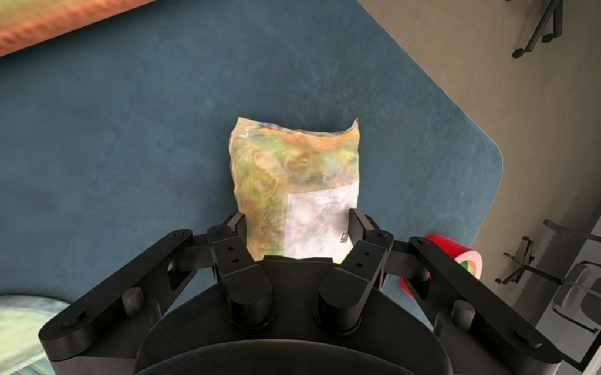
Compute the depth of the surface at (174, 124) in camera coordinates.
13.3 cm
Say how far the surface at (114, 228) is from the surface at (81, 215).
1.9 cm
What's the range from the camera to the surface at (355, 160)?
15.1 cm
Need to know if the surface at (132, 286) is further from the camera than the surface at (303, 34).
no
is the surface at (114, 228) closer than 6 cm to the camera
no
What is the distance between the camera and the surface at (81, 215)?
12.6 cm
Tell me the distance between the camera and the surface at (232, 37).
13.3 cm
